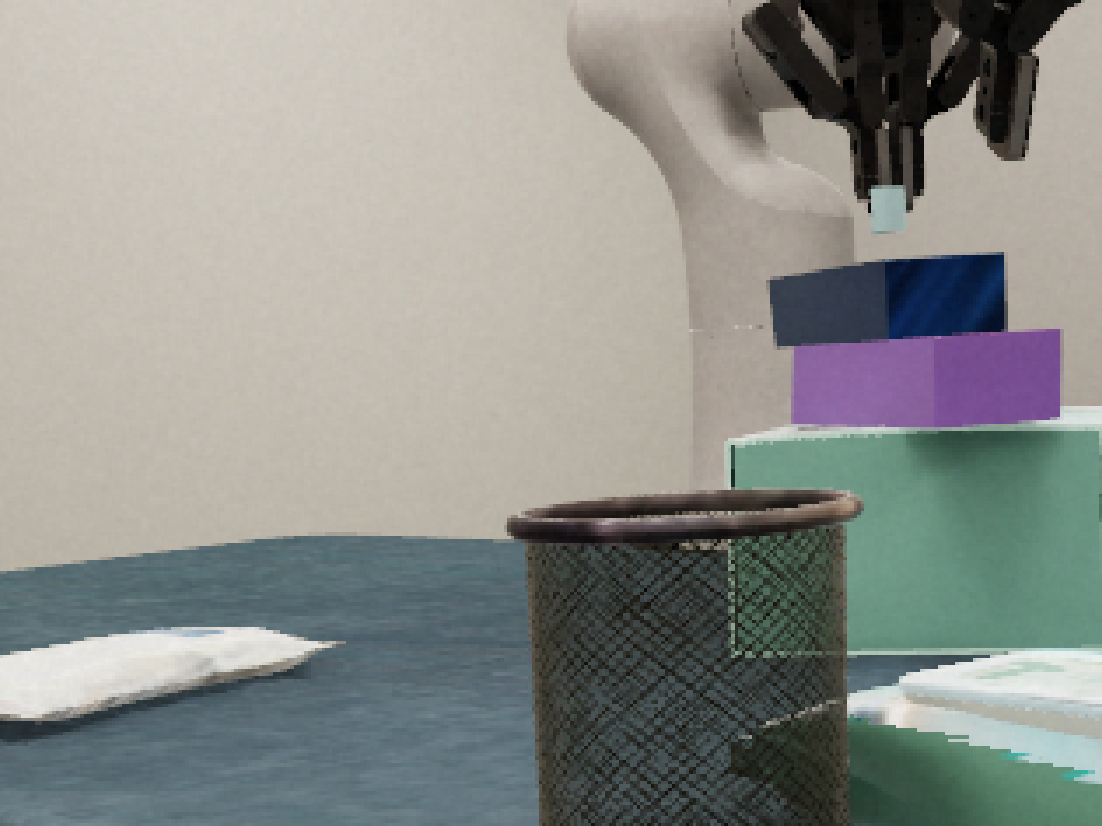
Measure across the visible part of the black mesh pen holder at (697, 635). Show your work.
Real size: about 7.8 cm
Edge pixels: (535, 715), (846, 693)
Size in pixels = sqrt((846 - 535)^2 + (715 - 693)^2) = 312 px
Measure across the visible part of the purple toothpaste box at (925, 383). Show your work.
Real size: about 3.7 cm
Edge pixels: (922, 336), (928, 426)
Size in pixels = sqrt((928 - 922)^2 + (426 - 336)^2) = 90 px
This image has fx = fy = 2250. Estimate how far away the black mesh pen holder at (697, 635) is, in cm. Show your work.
Depth = focal length * real size / size in pixels = 2250 * 7.8 / 312 = 56.2 cm
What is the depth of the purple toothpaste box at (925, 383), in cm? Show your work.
Depth = focal length * real size / size in pixels = 2250 * 3.7 / 90 = 92.5 cm
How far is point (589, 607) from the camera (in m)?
0.545
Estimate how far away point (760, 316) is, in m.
1.417
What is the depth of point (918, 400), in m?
0.928
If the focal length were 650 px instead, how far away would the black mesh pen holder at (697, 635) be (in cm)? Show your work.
Depth = focal length * real size / size in pixels = 650 * 7.8 / 312 = 16.2 cm
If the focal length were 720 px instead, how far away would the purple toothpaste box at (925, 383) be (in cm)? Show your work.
Depth = focal length * real size / size in pixels = 720 * 3.7 / 90 = 29.6 cm
